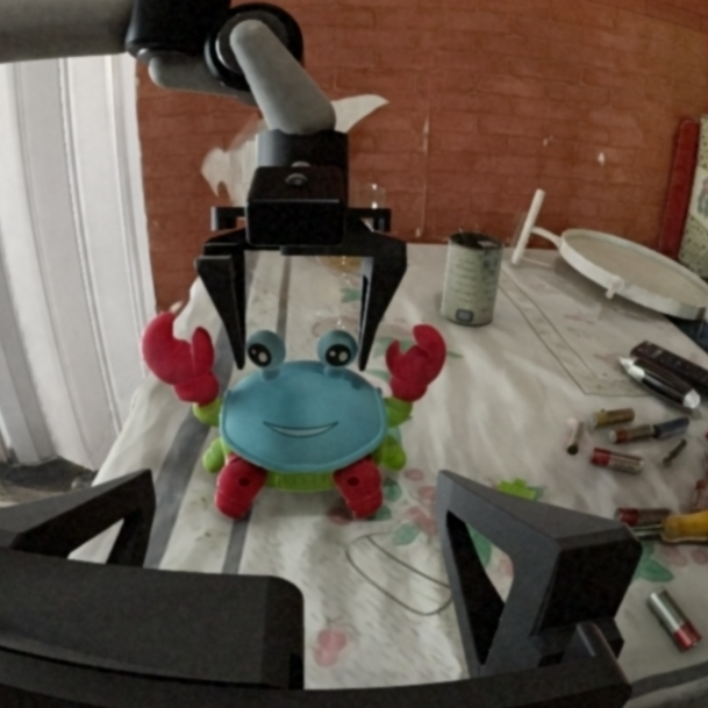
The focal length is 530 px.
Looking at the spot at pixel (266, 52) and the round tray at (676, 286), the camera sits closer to the spot at pixel (266, 52).
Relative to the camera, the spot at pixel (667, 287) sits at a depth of 29.9 inches.
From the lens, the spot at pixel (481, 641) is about 4.8 inches away.
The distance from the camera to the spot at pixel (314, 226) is 8.4 inches.
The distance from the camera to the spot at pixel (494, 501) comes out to 4.6 inches.
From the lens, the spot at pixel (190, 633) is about 2.6 inches away.
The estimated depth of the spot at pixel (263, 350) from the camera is 12.6 inches.
